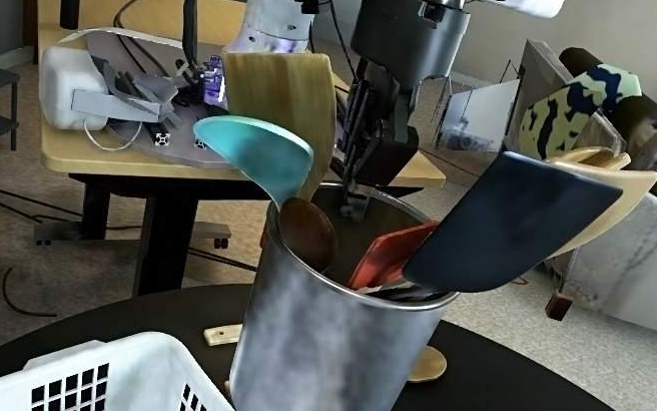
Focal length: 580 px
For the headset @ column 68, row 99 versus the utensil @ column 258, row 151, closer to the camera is the utensil.
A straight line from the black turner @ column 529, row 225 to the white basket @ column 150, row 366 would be 40.9cm long.
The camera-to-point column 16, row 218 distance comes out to 200.8cm.
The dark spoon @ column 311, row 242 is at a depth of 33.6cm.
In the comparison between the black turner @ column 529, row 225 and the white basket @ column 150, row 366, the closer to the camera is the black turner.
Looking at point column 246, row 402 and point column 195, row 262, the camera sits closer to point column 246, row 402.
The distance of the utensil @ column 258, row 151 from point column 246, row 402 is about 20.3cm.
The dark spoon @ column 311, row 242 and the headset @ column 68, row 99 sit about 60.7cm from each other.
